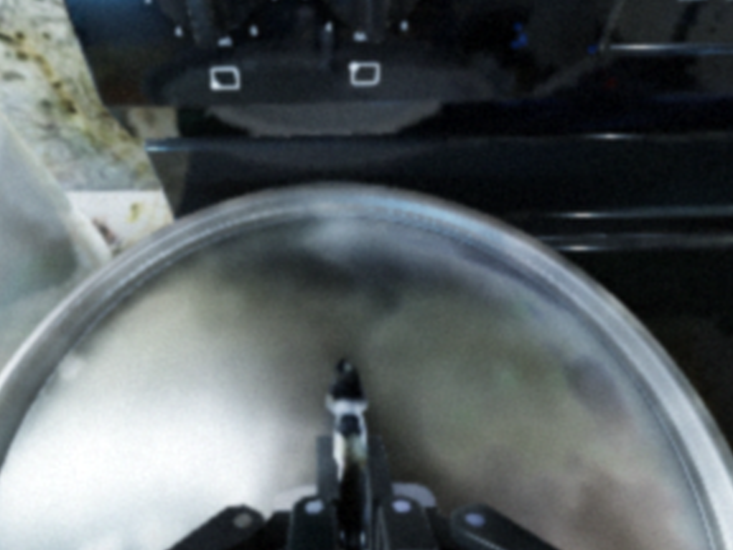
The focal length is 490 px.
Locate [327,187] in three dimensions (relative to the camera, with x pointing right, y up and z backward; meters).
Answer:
(-0.026, 0.050, -0.269)

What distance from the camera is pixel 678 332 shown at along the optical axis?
1.261 ft

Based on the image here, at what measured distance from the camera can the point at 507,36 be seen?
0.243 meters

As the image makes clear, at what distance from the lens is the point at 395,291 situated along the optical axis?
0.241 meters

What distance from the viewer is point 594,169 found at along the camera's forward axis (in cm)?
37.0

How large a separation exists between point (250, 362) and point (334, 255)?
0.072m

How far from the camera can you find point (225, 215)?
0.844 feet

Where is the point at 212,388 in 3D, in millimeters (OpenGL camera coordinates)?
(-69, -47, -205)

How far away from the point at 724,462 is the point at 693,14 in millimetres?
203

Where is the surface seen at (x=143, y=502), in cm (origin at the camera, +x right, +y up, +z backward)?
(-8.8, -8.6, -18.3)

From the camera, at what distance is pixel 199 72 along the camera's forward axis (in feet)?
0.782

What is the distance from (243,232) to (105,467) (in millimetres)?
131

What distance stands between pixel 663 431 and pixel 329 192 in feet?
0.629

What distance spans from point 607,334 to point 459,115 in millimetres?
140

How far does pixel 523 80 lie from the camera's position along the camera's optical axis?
10.28 inches

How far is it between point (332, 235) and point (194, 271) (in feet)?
0.246

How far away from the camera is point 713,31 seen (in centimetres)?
25.5

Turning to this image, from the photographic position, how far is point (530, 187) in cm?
38.1
